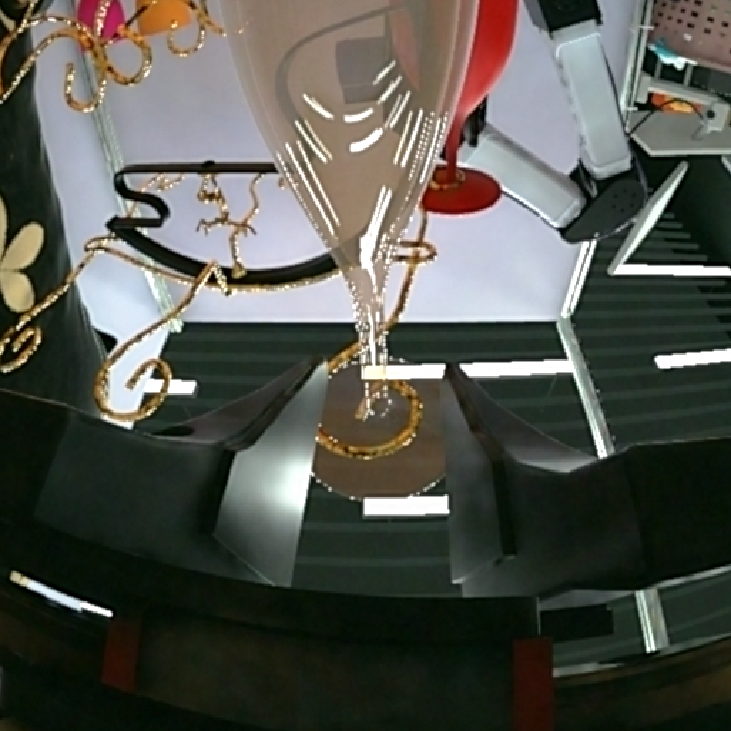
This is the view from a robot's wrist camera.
Query: In terms of depth, which comes first from the camera: the surface at column 307, row 305 or the pink basket near column 721, row 59? Answer in JSON.
Result: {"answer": "pink basket near column 721, row 59"}
Query: In terms of depth, which comes first from the camera: the surface at column 84, row 359 or the surface at column 7, row 4? Answer in JSON.
Result: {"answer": "surface at column 7, row 4"}
Query: In terms of depth, which comes first from the camera: the surface at column 64, row 374 or the surface at column 208, row 553? Answer in JSON.
Result: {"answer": "surface at column 208, row 553"}
